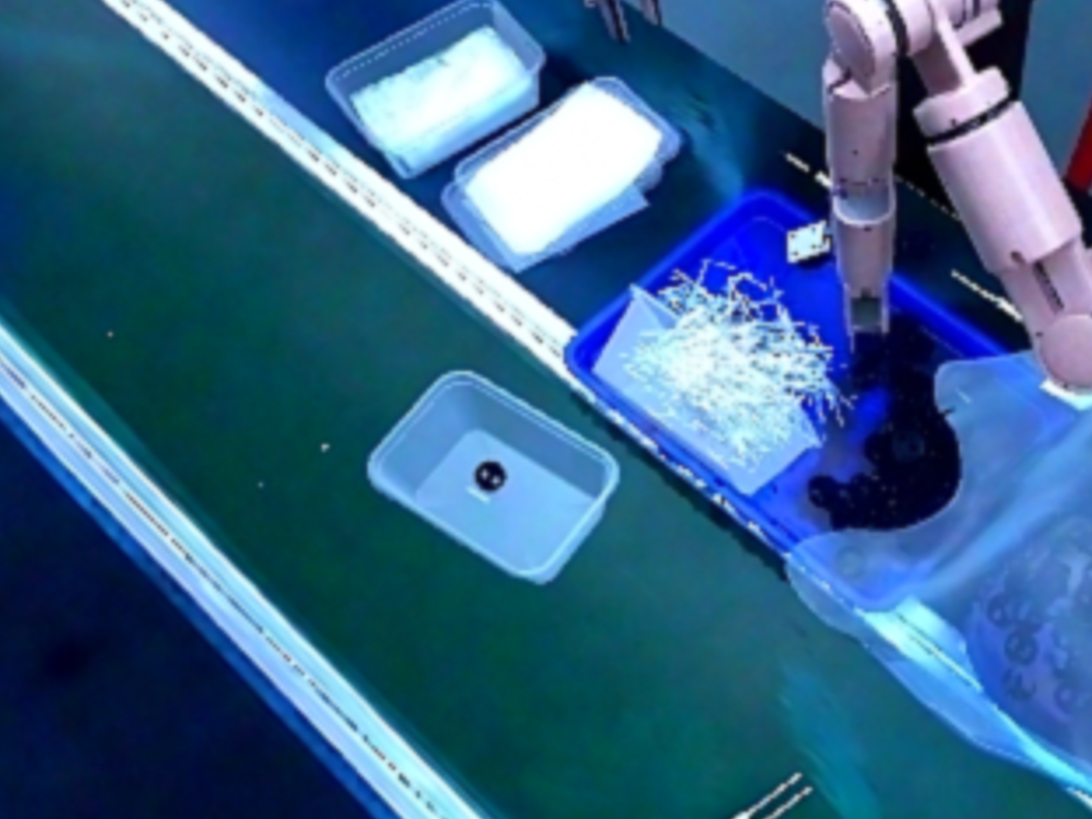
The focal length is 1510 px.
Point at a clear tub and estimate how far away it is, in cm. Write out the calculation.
Pixel: (530, 516)
Edges: (406, 415), (587, 532)
Size in the image = √((587 - 406)² + (532 - 415)²) = 216 px
Actual size ≈ 18.2 cm
Distance from the camera = focal length × actual size / size in the image = 1510 × 18.2 / 216 = 127.2 cm
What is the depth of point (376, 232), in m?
1.439
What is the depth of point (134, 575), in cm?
125.4
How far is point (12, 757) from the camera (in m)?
1.177
